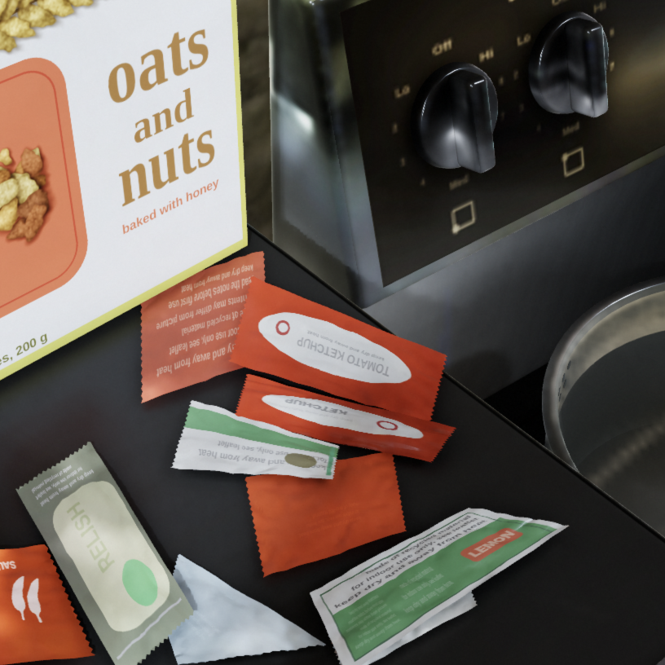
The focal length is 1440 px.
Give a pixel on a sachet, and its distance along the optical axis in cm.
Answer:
[214,447], 47.2 cm

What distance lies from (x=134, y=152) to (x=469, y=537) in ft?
0.555

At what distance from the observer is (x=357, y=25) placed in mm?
598

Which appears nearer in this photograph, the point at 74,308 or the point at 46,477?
the point at 46,477

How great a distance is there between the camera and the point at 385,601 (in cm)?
42.1

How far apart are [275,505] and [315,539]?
0.062 ft

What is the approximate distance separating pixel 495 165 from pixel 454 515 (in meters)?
0.267

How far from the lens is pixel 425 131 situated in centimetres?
63.1

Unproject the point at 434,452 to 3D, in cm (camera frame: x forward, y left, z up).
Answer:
(47.3, -3.4, -3.9)

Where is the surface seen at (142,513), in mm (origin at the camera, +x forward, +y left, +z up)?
(456, 60, -57)

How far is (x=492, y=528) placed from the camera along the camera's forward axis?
445 millimetres

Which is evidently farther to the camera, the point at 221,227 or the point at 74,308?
the point at 221,227

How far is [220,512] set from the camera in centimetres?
45.8

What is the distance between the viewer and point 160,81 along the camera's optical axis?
47.6 centimetres

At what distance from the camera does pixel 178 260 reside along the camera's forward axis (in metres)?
0.526

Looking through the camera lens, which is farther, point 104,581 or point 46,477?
point 46,477

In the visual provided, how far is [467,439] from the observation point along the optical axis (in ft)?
1.586

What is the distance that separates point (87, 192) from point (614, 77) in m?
0.322
